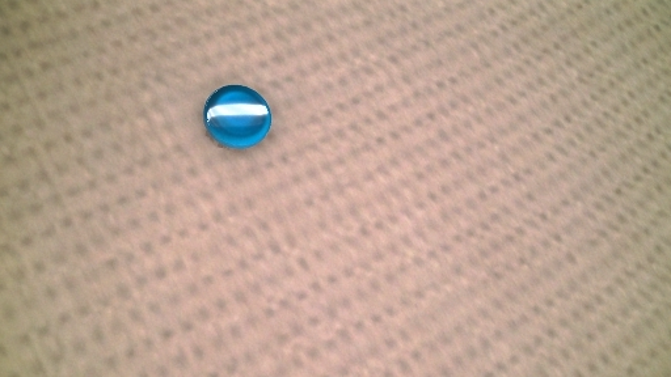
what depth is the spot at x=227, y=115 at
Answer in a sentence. Relative to the camera, the spot at x=227, y=115 sits at a depth of 36.0 centimeters.
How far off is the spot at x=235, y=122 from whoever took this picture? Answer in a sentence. By my estimate, the spot at x=235, y=122 is 36.0 centimeters from the camera.
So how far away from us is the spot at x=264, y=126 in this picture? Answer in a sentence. From the viewpoint of this photo, the spot at x=264, y=126 is 36.4 centimeters away.
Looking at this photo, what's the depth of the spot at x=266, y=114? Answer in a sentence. The range from the camera to the spot at x=266, y=114 is 36.7 centimeters.
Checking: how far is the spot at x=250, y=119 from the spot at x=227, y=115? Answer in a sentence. As the crow flies, the spot at x=250, y=119 to the spot at x=227, y=115 is 1.0 centimeters.
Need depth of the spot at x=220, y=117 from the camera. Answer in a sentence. The spot at x=220, y=117 is at a depth of 35.9 centimeters.
